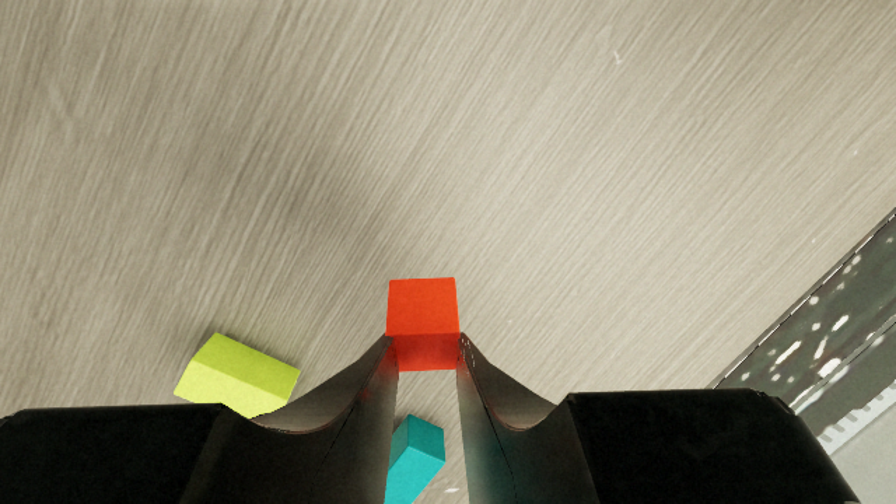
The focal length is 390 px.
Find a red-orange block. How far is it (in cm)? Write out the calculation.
Pixel: (420, 303)
Edge pixels: (420, 278), (424, 370)
Size in pixels = √((424 - 420)² + (370 - 278)²) = 92 px
Real size ≈ 3.4 cm
Depth = focal length × real size / size in pixels = 390 × 3.4 / 92 = 14.4 cm
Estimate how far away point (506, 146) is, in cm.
19.0
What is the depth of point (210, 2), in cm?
16.1
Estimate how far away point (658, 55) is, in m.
0.181
